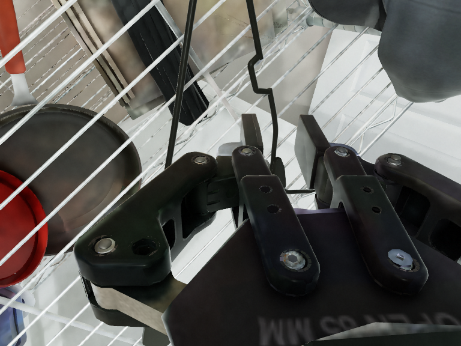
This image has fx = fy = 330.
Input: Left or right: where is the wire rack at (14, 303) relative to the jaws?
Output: Left.
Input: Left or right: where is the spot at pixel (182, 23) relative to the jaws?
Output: Left.
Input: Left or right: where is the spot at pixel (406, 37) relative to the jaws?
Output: Right.
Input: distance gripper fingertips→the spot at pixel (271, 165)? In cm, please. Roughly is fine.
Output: 18 centimetres.
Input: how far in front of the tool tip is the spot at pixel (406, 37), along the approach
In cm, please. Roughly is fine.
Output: 15 centimetres.
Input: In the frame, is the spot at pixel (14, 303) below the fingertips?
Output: Yes.
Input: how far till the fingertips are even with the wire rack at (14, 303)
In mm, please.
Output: 17 millimetres.
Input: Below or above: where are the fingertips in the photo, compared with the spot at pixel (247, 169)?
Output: Above.
